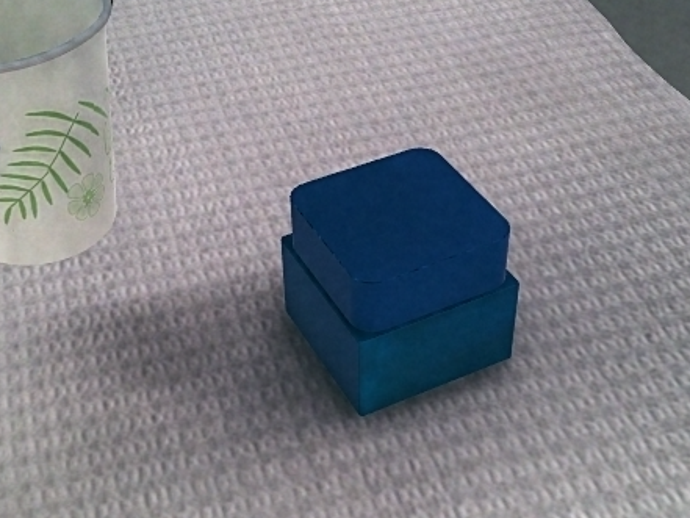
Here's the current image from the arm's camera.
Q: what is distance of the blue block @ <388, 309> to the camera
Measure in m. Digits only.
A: 0.370
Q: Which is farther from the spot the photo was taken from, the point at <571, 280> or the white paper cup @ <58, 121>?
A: point at <571, 280>
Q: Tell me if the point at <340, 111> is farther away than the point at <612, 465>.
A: yes
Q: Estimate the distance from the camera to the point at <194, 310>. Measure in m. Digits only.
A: 0.440
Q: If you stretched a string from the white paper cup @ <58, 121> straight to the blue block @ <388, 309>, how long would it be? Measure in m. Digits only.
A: 0.119
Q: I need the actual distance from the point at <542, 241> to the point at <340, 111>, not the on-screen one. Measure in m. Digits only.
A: 0.129
